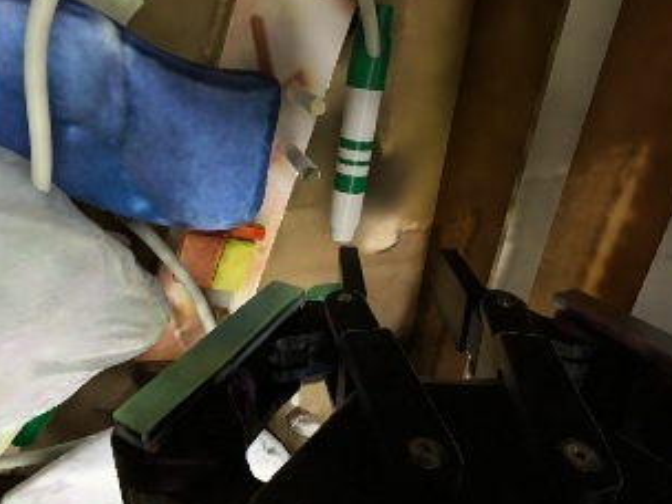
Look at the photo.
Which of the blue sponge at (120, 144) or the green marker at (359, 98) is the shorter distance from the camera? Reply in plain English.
The blue sponge is nearer the lens.
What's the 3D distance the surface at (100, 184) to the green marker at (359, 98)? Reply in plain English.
Roughly 12.1 centimetres.
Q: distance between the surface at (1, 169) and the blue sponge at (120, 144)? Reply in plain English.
About 3.9 centimetres apart.
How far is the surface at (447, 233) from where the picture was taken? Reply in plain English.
26.2 centimetres or so.
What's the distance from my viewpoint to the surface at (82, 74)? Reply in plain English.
14.2 centimetres, roughly.
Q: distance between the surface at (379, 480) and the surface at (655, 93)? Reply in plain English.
14.7 centimetres
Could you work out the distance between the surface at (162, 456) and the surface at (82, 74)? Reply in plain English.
Approximately 13.0 centimetres.
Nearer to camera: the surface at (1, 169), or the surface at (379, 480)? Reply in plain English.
The surface at (379, 480), it seems.
